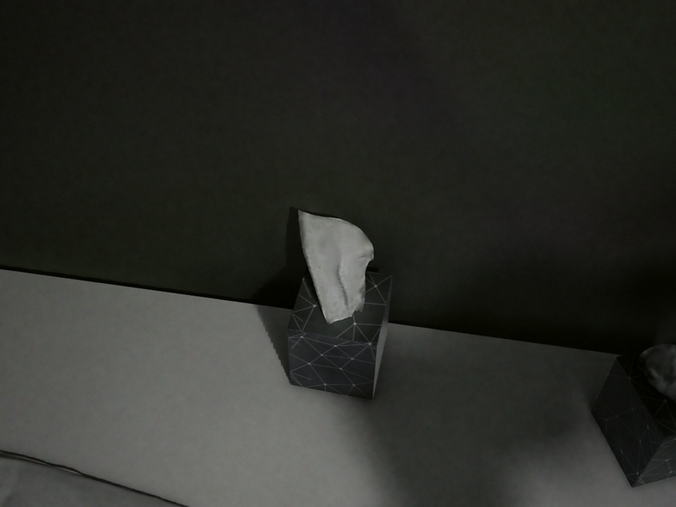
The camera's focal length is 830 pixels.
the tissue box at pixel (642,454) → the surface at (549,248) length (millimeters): 256
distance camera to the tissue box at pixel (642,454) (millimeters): 939
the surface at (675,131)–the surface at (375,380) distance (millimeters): 453
